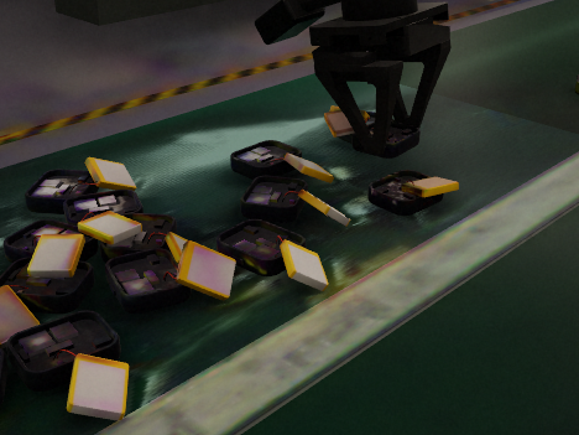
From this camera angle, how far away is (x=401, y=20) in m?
0.574

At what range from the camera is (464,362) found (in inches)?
16.96

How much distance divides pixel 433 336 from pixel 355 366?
5.3 centimetres

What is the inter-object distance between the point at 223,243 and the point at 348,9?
0.670ft

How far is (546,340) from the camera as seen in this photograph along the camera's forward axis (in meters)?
0.448

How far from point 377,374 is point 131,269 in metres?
0.165

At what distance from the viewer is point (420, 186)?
58.2cm

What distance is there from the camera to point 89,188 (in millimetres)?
593

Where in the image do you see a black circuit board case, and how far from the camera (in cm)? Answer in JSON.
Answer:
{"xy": [402, 138], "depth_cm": 64.4}

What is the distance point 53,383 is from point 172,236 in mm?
134

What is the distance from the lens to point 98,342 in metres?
0.427

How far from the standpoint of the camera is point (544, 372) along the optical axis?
0.423 metres

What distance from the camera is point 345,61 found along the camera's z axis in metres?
0.587

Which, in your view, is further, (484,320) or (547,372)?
(484,320)

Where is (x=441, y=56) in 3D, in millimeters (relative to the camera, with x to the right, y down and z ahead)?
(117, -124, 626)

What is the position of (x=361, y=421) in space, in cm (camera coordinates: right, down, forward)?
(3.5, 9.8, 39.0)

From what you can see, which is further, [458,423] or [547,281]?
[547,281]

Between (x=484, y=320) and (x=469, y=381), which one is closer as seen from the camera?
(x=469, y=381)
